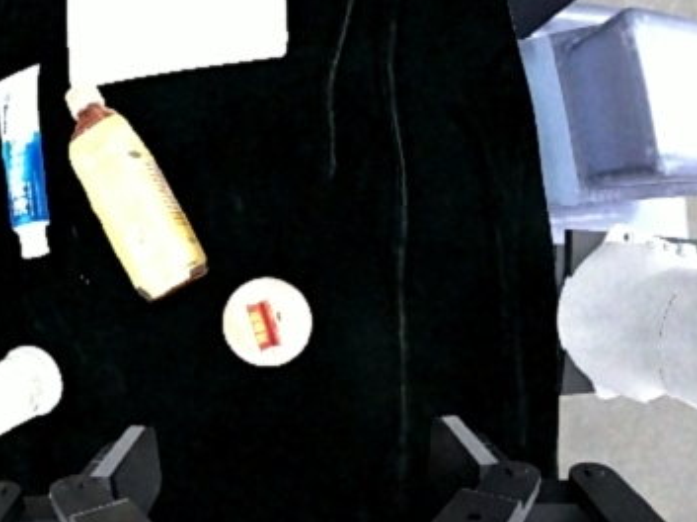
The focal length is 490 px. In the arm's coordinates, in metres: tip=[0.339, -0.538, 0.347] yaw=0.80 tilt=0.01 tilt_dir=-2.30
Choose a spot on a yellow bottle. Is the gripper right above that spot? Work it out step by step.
Yellow bottle: pixel (113, 171)
Going straight down, the gripper lands at: (293, 312)
Gap right in the image ≈ -0.144 m
Gap up in the image ≈ 0.127 m
Image right, in the arm's axes = (cos(yaw), sin(yaw)) = (cos(0.80), sin(0.80)) = (0.697, 0.717)
Image up, in the arm's axes = (-sin(yaw), cos(yaw)) = (-0.717, 0.697)
Move = gap right × image right + gap up × image up = -0.144 × (0.697, 0.717) + 0.127 × (-0.717, 0.697) = (-0.191, -0.015) m
Target = tip + move = (0.339, -0.538) + (-0.191, -0.015) = (0.148, -0.553) m
Length of the move = √((-0.191)² + (-0.015)²) = 0.192 m
Lined up (within 0.02 m)? 0.192 ≥ 0.02, so no
